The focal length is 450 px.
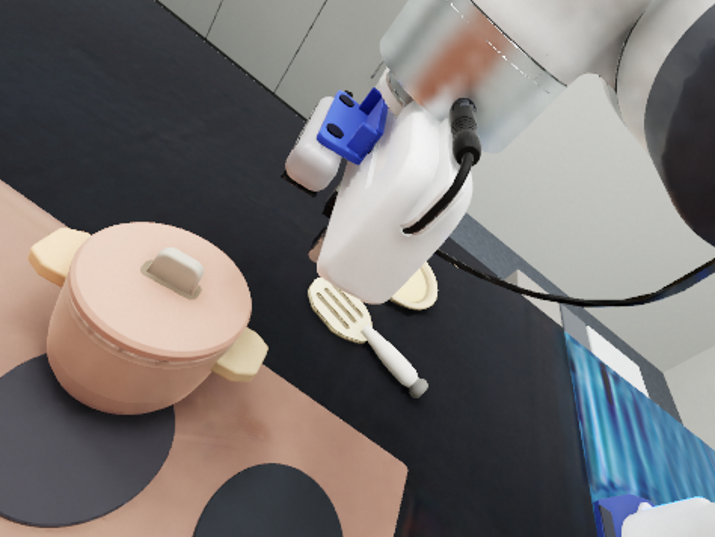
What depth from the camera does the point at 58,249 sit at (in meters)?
0.26

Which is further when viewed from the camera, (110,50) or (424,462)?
(110,50)

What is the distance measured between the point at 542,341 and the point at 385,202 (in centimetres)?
64.2

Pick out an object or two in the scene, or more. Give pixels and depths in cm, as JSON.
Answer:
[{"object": "pink pot lid", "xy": [177, 290], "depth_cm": 26.6}]

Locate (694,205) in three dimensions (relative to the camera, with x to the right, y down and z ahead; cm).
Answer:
(11.1, -2.1, 14.0)

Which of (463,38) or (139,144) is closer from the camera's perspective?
(463,38)

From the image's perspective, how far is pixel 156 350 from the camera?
0.773 feet

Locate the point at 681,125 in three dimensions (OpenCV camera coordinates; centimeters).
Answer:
(10.0, -4.4, 13.0)

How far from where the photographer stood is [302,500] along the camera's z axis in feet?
1.03

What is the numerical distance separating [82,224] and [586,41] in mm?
397

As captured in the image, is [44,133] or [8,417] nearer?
[8,417]

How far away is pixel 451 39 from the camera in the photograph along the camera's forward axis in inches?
7.33

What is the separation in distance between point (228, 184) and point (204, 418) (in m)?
0.30

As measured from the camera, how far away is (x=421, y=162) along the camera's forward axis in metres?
0.17

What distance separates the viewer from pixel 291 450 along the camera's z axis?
1.101 ft

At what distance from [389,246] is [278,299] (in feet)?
0.97

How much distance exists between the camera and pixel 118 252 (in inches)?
10.27

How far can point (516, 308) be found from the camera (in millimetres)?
749
